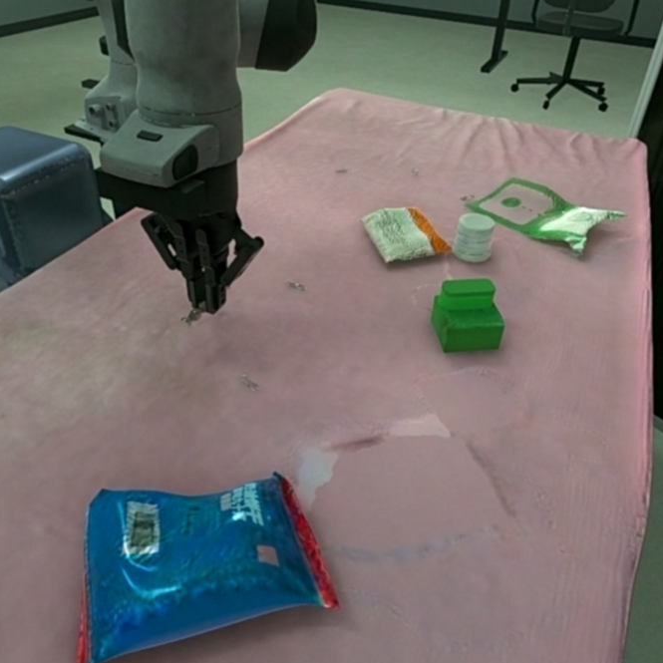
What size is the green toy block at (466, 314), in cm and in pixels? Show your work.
Physical size ≈ 8.1 cm
Edges: (464, 279), (469, 350)
Apparent size = √((469 - 464)² + (350 - 279)²) = 71 px
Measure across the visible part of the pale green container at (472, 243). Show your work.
Physical size ≈ 5.0 cm
Edges: (454, 241), (491, 246)
Apparent size = √((491 - 454)² + (246 - 241)²) = 37 px
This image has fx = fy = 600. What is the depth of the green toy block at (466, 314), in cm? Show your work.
Depth = focal length × physical size / apparent size = 600 × 8.1 / 71 = 68.5 cm
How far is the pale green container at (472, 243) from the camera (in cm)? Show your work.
Depth = focal length × physical size / apparent size = 600 × 5.0 / 37 = 81.1 cm
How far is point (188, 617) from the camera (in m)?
0.38
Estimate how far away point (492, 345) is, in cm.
67.8
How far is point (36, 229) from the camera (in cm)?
98.8
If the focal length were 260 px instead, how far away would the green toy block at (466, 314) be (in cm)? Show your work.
Depth = focal length × physical size / apparent size = 260 × 8.1 / 71 = 29.7 cm
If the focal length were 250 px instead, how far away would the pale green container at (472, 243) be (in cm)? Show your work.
Depth = focal length × physical size / apparent size = 250 × 5.0 / 37 = 33.8 cm
